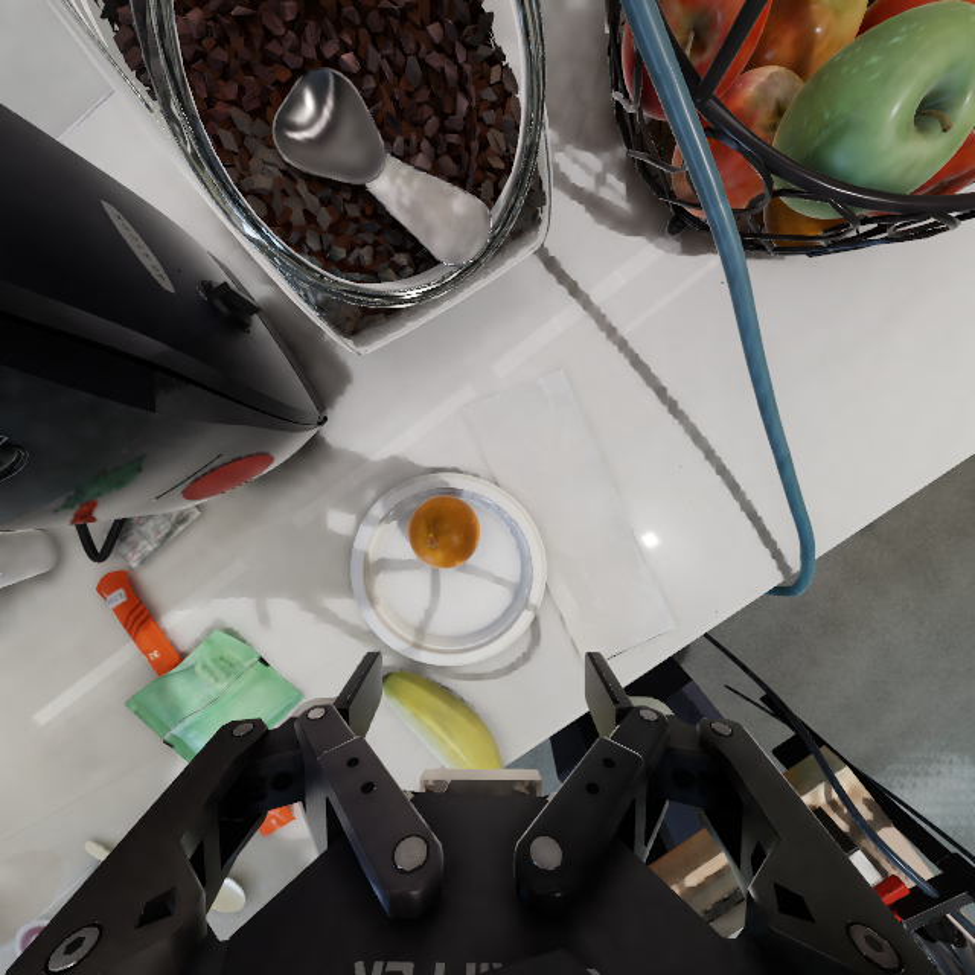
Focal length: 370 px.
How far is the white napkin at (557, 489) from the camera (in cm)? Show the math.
Actual span ≈ 22.9 cm
Edges: (512, 388), (629, 648)
Apparent span = √((629 - 512)² + (648 - 388)²) = 285 px
Depth = focal length × actual span / apparent span = 370 × 22.9 / 285 = 29.7 cm
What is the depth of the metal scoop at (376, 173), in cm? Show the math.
Actual span ≈ 11.8 cm
Edges: (288, 93), (471, 260)
Apparent span = √((471 - 288)² + (260 - 93)²) = 248 px
Depth = focal length × actual span / apparent span = 370 × 11.8 / 248 = 17.6 cm
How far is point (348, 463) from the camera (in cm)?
28.9
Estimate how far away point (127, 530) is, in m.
0.291
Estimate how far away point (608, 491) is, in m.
0.287
